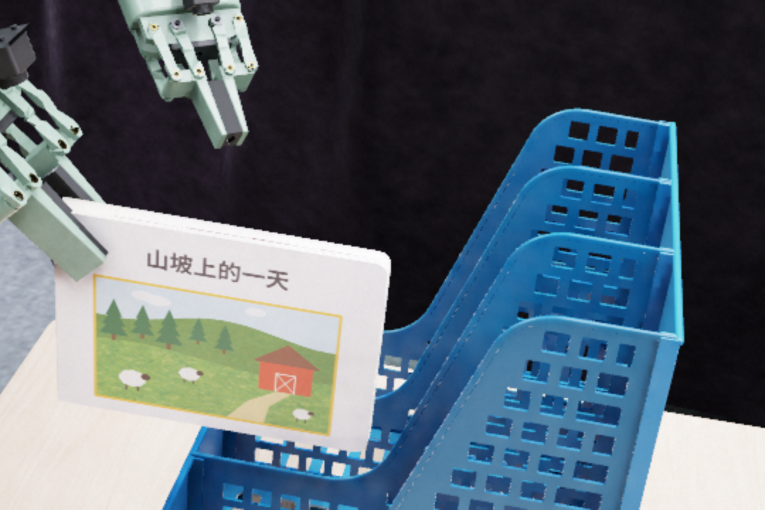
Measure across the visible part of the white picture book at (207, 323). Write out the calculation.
Actual size ≈ 17.9 cm
Opposite edges: (55, 297), (379, 353)
Size in the image = sqrt((379 - 55)^2 + (353 - 297)^2) = 329 px
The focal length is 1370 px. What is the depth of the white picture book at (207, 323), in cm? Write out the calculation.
Distance from the camera = focal length * actual size / size in the image = 1370 * 17.9 / 329 = 74.5 cm
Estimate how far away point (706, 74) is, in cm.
188.0
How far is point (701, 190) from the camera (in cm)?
195.3
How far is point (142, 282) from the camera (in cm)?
73.4
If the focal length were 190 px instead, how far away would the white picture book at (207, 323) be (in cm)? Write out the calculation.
Distance from the camera = focal length * actual size / size in the image = 190 * 17.9 / 329 = 10.3 cm
